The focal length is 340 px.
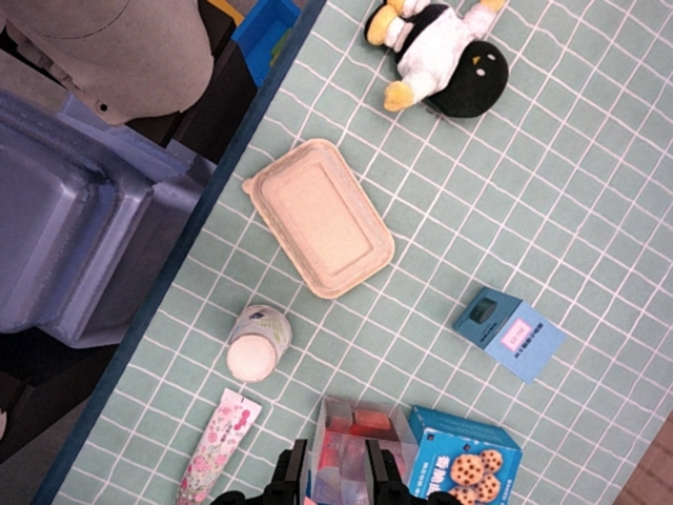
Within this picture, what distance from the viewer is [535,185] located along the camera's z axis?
44.5 cm

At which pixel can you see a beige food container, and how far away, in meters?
(338, 214), 0.374 meters

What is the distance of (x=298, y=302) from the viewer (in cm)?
43.7

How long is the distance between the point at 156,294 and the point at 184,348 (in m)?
0.079

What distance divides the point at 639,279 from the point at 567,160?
19.6 centimetres

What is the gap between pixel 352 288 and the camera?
1.444 ft

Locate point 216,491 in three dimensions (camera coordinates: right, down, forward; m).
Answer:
(-0.162, 0.321, 0.452)

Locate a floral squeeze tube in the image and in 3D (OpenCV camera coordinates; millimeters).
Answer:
(222, 432), at (-145, 229, 427)

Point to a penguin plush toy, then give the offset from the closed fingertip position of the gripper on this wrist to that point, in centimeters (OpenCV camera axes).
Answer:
[440, 64], offset (11.4, -31.8, 19.6)

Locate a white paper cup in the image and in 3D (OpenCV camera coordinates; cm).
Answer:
[248, 359], at (-9.3, 11.4, 35.8)

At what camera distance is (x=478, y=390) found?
464 millimetres

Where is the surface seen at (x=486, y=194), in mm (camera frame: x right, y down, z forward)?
(197, -77, 441)

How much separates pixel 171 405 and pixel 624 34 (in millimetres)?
758

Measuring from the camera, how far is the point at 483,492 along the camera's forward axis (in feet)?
1.377

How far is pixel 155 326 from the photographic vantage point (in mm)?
427

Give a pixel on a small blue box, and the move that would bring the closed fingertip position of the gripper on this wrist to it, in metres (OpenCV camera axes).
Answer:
(493, 311), offset (0.185, -0.040, 0.220)

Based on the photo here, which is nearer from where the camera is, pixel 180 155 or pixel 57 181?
pixel 57 181

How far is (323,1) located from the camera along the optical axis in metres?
0.410

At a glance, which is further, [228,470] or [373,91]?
[228,470]

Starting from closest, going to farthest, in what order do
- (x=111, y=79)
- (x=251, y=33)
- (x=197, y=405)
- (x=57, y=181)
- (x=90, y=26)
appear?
(x=90, y=26) < (x=111, y=79) < (x=57, y=181) < (x=197, y=405) < (x=251, y=33)

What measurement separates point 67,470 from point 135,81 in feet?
1.606

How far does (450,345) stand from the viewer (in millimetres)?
456
